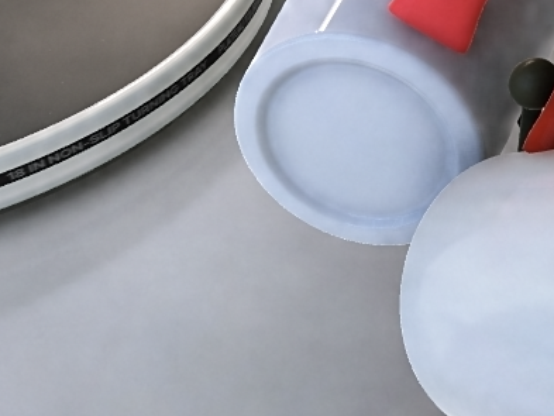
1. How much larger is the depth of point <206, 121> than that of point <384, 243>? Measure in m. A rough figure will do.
Close to 0.22 metres.
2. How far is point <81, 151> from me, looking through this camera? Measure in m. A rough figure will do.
Maybe 0.46 metres.
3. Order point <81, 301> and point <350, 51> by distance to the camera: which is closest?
It's point <350, 51>.
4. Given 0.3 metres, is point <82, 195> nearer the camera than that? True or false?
false
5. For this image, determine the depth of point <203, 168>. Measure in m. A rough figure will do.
0.48 metres, roughly.
